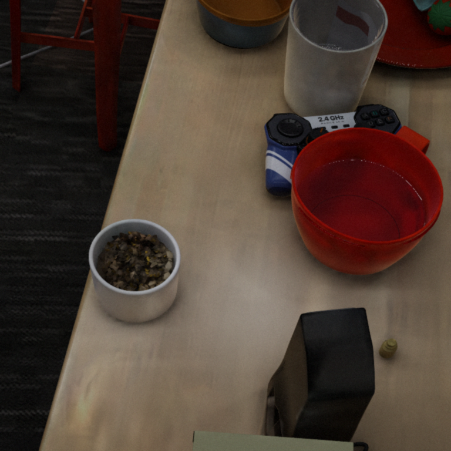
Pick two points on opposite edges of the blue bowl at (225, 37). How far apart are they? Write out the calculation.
Physical size ~ 8.9 cm
Opposite edges: (199, 21), (279, 33)
Apparent size = sqrt((279 - 199)**2 + (33 - 21)**2) = 81 px
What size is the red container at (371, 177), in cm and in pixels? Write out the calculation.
Physical size ~ 14.3 cm
Opposite edges: (294, 218), (440, 177)
Apparent size = sqrt((440 - 294)**2 + (218 - 177)**2) = 152 px
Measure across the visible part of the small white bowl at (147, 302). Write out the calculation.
Physical size ~ 9.3 cm
Opposite edges: (134, 219), (134, 322)
Apparent size = 322 - 219 = 103 px
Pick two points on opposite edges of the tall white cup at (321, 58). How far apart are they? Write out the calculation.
Physical size ~ 9.1 cm
Opposite edges: (286, 58), (375, 58)
Apparent size = 375 - 286 = 89 px
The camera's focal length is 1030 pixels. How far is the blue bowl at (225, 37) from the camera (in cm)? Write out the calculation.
Depth = focal length * physical size / apparent size = 1030 * 8.9 / 81 = 113.2 cm
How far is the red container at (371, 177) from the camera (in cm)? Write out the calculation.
Depth = focal length * physical size / apparent size = 1030 * 14.3 / 152 = 96.9 cm
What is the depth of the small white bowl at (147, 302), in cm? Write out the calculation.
Depth = focal length * physical size / apparent size = 1030 * 9.3 / 103 = 93.0 cm
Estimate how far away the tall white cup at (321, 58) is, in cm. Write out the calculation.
Depth = focal length * physical size / apparent size = 1030 * 9.1 / 89 = 105.3 cm
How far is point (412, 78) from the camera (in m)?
1.145
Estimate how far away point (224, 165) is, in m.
1.056
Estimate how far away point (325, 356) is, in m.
0.760
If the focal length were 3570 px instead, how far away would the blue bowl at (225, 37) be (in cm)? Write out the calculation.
Depth = focal length * physical size / apparent size = 3570 * 8.9 / 81 = 392.3 cm
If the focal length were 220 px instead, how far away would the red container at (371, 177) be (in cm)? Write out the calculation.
Depth = focal length * physical size / apparent size = 220 * 14.3 / 152 = 20.7 cm
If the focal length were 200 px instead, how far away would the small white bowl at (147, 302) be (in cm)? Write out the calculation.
Depth = focal length * physical size / apparent size = 200 * 9.3 / 103 = 18.1 cm
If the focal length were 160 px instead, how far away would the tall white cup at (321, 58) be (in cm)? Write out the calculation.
Depth = focal length * physical size / apparent size = 160 * 9.1 / 89 = 16.4 cm
